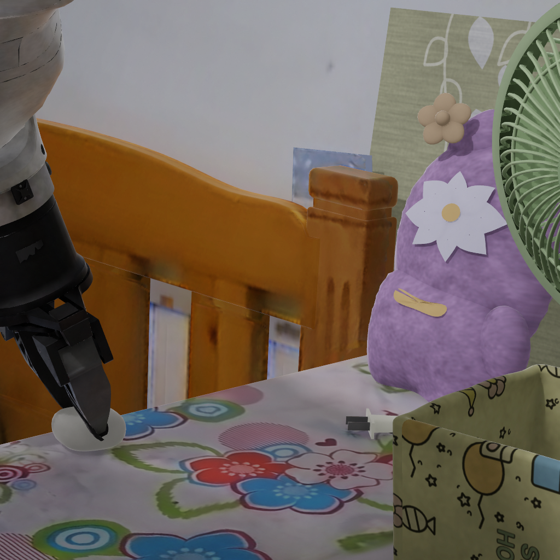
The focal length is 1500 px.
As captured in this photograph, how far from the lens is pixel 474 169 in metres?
1.162

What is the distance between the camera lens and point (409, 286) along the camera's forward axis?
117.8cm

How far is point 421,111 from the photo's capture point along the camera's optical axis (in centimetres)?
117.6

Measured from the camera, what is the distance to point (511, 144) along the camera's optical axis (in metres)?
1.016

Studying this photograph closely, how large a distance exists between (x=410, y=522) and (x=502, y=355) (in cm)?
33.5

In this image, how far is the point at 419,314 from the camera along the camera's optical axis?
116.7 centimetres

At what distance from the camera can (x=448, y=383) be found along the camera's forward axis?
1161 millimetres

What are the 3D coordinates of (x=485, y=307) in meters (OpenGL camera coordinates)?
(0.158, -0.021, -1.153)

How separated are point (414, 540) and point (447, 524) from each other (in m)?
0.026

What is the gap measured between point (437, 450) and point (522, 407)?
5.15 inches

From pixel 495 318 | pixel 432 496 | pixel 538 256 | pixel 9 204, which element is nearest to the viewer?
pixel 432 496

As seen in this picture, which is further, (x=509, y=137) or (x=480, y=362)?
(x=480, y=362)

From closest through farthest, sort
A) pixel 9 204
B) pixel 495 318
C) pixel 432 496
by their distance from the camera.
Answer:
1. pixel 432 496
2. pixel 9 204
3. pixel 495 318

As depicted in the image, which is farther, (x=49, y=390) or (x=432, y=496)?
(x=49, y=390)

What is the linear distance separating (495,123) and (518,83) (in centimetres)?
4.7

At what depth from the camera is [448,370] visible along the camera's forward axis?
1.159 meters

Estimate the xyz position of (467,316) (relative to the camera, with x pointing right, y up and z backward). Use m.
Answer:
(0.145, -0.028, -1.153)

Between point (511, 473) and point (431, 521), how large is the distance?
0.062m

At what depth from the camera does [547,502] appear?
2.517ft

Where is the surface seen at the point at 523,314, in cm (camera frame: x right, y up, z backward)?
(18.7, -2.7, -115.3)

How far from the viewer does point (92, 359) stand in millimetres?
959

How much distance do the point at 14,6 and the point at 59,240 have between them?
33.6cm

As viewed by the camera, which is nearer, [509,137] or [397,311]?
[509,137]
